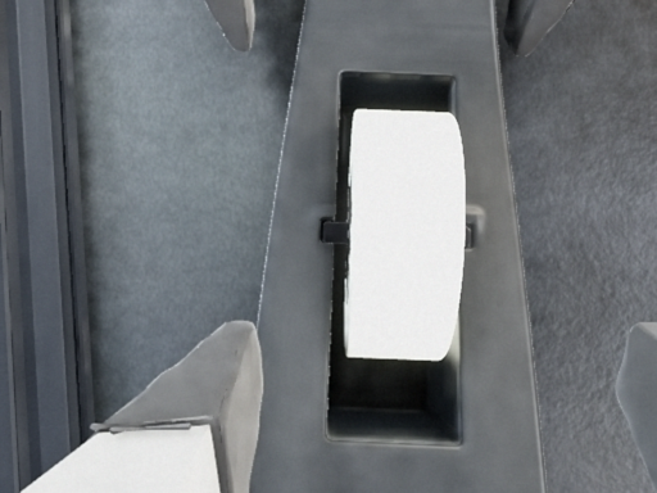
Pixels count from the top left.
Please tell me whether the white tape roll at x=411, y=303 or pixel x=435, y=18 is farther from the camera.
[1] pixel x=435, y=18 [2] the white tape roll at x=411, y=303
1
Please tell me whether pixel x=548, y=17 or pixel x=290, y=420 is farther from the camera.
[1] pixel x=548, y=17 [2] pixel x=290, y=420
1
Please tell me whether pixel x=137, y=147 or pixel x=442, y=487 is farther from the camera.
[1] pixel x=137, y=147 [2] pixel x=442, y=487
1
